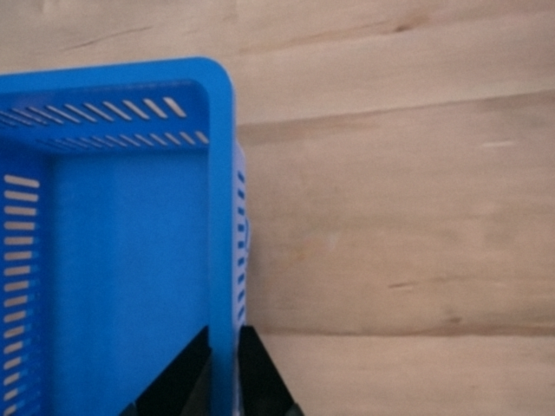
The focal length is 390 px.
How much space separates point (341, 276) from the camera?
24.4cm

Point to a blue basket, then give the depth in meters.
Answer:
(107, 269), 0.165 meters

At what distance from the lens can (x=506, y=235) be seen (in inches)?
8.96

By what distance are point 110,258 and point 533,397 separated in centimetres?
24.0

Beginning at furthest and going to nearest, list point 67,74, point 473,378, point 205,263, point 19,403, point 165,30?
point 165,30, point 473,378, point 19,403, point 205,263, point 67,74

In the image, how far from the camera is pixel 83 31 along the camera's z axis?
0.277 metres

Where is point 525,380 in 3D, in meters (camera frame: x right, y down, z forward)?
(0.141, 0.098, 0.226)

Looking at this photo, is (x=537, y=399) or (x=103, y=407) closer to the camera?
(x=103, y=407)

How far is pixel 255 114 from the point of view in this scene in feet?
0.834

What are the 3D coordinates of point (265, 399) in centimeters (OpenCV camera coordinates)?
(-0.2, 3.7, 7.6)

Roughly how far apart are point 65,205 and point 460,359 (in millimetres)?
229

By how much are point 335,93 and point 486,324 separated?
6.46 inches

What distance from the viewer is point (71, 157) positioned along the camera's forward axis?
16.8cm

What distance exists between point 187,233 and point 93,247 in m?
0.044

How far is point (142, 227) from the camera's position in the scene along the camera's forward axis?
162 mm

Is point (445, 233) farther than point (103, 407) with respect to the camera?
Yes

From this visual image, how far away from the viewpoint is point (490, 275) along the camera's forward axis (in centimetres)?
22.9

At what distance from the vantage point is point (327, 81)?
246 mm
